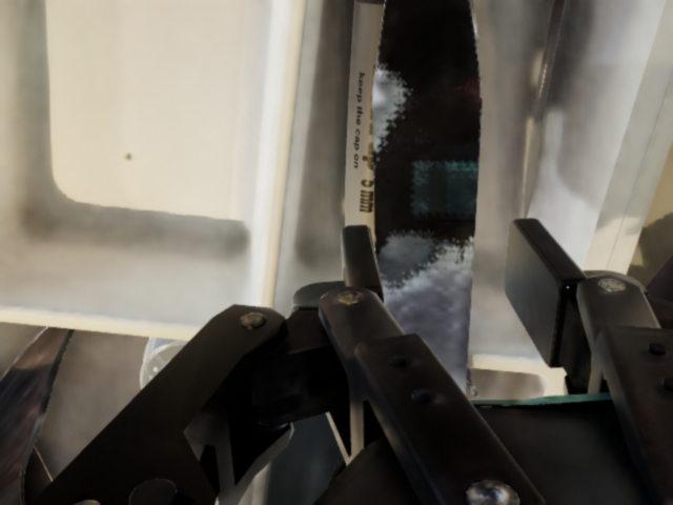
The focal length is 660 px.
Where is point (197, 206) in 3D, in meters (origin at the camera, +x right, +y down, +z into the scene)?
(-0.047, -0.015, 0.222)

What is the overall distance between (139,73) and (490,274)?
136 mm

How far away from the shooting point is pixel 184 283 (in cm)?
20.9

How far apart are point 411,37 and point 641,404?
108 millimetres

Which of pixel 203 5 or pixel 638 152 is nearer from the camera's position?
pixel 638 152

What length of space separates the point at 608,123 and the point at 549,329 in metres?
0.077

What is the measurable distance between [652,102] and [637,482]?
0.119 meters

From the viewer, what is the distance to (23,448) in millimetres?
233

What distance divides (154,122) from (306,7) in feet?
0.248

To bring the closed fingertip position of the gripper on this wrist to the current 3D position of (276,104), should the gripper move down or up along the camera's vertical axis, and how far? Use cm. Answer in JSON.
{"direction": "up", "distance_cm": 3.8}

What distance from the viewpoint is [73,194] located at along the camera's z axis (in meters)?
0.219

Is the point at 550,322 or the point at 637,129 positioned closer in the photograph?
the point at 550,322

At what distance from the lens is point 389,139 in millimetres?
173

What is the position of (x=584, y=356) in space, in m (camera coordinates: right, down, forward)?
(0.049, 0.020, 0.129)

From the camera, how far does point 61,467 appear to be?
0.266m

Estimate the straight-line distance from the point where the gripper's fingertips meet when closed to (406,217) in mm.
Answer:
14

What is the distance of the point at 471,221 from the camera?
0.584 feet

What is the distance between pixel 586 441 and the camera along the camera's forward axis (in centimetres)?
9.0

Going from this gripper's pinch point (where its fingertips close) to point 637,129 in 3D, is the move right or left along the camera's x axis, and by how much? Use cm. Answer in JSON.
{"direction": "right", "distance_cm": 5.2}

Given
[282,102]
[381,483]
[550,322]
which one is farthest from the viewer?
[282,102]

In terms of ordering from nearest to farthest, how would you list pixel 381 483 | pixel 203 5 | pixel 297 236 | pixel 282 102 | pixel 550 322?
pixel 381 483
pixel 550 322
pixel 282 102
pixel 203 5
pixel 297 236

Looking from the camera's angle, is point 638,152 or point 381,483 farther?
point 638,152

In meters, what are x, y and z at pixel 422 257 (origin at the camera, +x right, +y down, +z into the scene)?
(0.024, 0.001, 0.183)

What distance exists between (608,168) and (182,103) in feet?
0.425

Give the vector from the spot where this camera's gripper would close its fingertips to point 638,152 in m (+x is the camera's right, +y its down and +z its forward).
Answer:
(0.054, -0.028, 0.001)

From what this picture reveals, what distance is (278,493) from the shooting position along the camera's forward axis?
267mm

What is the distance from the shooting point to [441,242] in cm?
18.1
